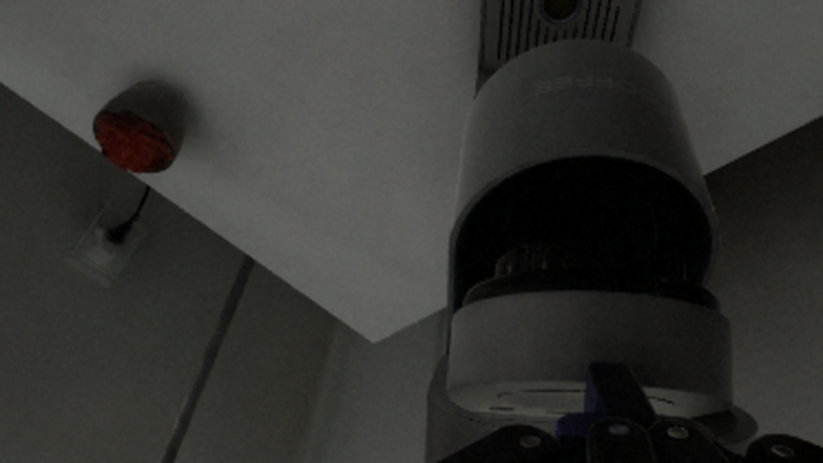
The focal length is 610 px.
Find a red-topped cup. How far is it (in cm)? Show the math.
Location: (151, 105)
Edge pixels: (110, 162), (180, 93)
Span in pixels = √((180 − 110)² + (162 − 93)²) = 98 px
Physical span ≈ 8.0 cm
Depth = focal length × physical span ÷ span in pixels = 610 × 8.0 ÷ 98 = 49.8 cm
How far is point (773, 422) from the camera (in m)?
0.60
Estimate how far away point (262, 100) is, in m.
0.51
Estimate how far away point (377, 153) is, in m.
0.55
